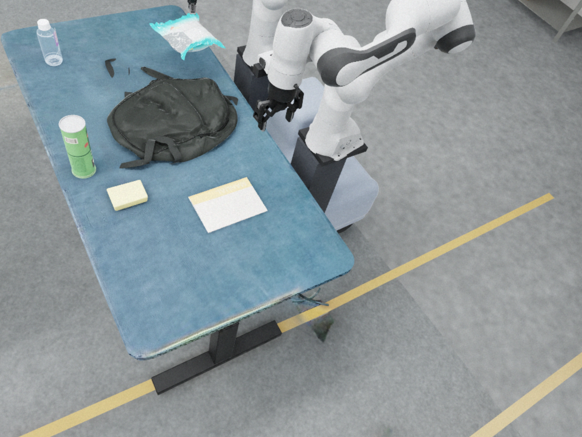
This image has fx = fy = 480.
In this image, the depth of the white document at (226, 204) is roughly 154 centimeters.
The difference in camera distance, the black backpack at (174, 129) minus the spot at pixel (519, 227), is -111 centimeters.
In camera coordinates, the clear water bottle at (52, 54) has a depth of 172 centimeters.
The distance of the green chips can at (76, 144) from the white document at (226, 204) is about 47 centimeters.
